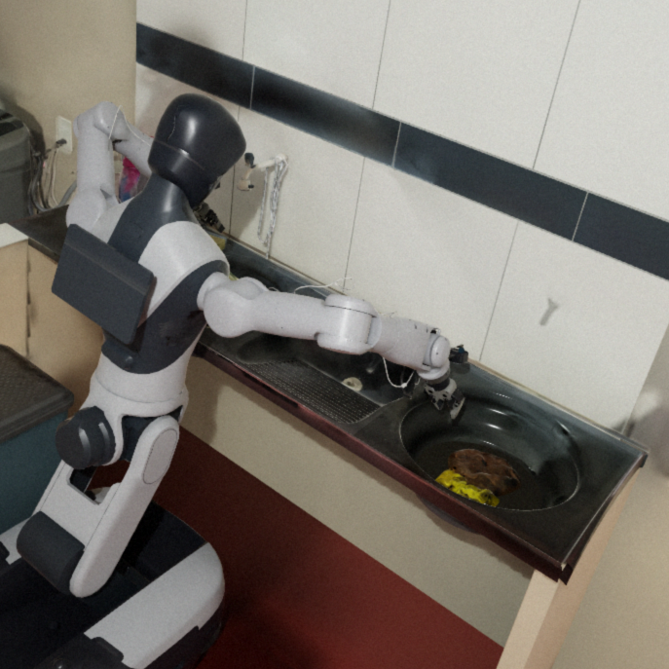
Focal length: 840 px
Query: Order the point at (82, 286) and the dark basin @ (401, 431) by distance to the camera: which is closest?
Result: The point at (82, 286) is the nearer one.
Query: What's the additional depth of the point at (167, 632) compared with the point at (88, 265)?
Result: Around 1.2 ft deeper.
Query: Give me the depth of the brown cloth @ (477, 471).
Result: About 7.2 ft.
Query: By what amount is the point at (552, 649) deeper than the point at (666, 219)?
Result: The point at (552, 649) is farther by 1.6 ft.
